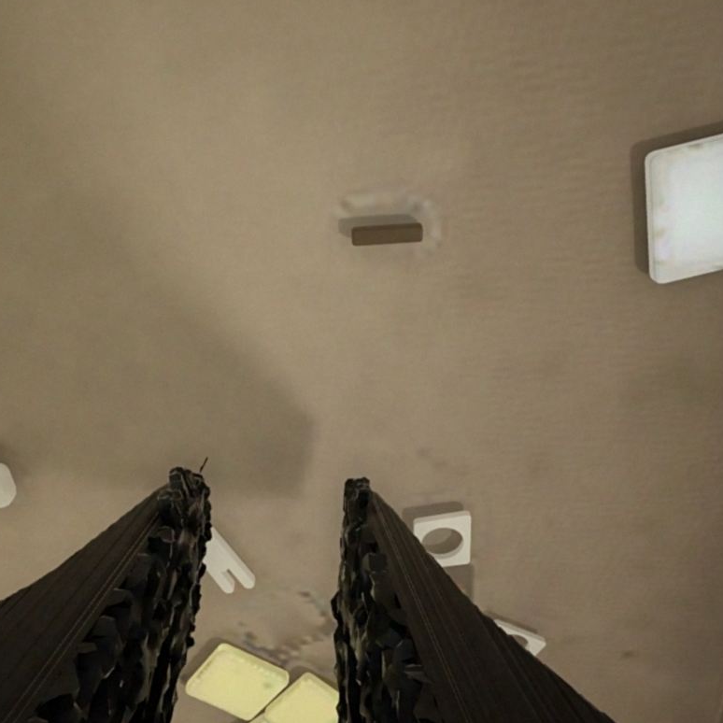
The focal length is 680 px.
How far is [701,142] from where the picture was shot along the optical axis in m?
0.082

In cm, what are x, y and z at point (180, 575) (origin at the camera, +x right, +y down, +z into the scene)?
(-2.2, 2.6, 8.2)

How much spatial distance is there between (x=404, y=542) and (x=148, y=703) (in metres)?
0.033

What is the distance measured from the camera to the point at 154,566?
64 mm

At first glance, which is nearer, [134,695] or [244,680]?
[134,695]

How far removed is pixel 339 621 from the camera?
0.092 m

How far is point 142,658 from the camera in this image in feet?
0.204

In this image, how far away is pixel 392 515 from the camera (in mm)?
83

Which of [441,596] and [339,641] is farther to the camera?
[339,641]

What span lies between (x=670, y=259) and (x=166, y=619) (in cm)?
7.4

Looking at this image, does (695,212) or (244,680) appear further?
(244,680)

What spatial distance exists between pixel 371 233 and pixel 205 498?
0.042m

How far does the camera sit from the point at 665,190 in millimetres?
84

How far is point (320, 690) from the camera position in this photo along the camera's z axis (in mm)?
126

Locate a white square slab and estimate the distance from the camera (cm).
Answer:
[688,181], 8.3 cm

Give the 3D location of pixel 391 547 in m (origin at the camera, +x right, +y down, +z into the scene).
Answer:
(0.003, 0.020, 0.073)

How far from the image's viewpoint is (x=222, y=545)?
0.359ft

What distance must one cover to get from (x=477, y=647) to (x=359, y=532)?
0.027m
